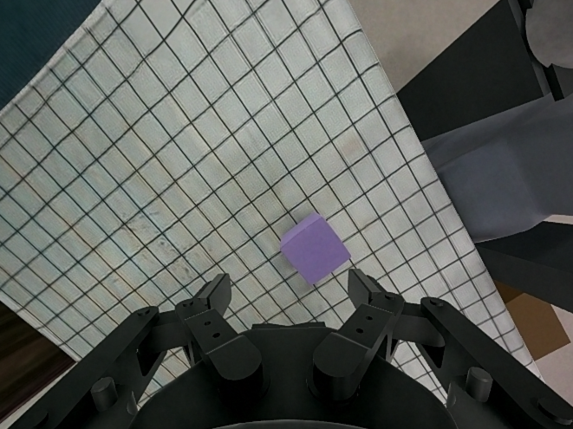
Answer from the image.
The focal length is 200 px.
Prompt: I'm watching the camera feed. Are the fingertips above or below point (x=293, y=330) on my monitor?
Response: In the 2D image, the fingertips are above point (x=293, y=330).

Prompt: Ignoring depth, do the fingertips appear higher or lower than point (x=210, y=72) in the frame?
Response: The fingertips are lower in the frame.

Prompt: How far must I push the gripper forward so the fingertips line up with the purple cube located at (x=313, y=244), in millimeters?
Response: Roughly 113 mm ahead of the tips.

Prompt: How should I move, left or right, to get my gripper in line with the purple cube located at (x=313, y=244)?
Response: Going by the photo, right.

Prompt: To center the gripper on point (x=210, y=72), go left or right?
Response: Left for point (x=210, y=72).

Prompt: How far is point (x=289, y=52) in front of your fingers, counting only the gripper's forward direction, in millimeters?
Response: Point (x=289, y=52) is 181 mm ahead.

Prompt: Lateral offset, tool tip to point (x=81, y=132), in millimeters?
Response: That's 301 mm to the left.

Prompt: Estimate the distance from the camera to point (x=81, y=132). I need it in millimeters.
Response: Roughly 292 mm.

